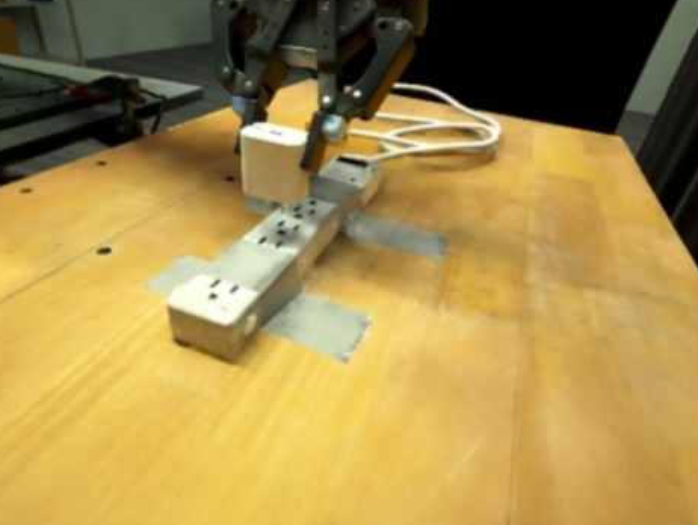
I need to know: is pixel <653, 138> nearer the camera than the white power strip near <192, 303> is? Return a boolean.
False
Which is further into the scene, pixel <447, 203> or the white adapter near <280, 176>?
Pixel <447, 203>
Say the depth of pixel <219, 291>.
25.5 cm
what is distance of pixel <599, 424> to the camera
23.6 cm
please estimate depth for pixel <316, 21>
27.6 cm
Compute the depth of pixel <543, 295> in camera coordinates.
33.2 cm
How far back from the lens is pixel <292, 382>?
24.0 cm
